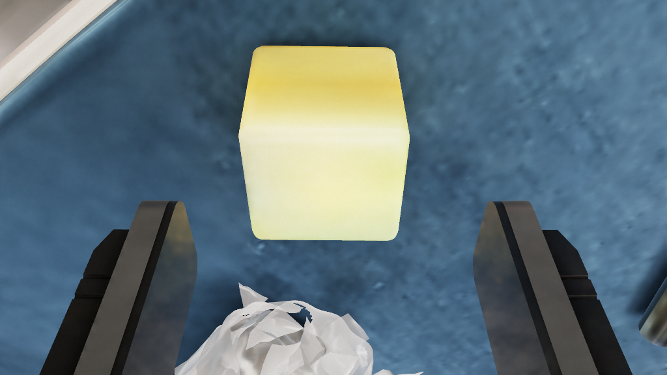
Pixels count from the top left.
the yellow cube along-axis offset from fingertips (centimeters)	1.7
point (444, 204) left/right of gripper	right
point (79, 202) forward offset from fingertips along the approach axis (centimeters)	5.5
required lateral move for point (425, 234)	right
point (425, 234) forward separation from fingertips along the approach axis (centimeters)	5.4
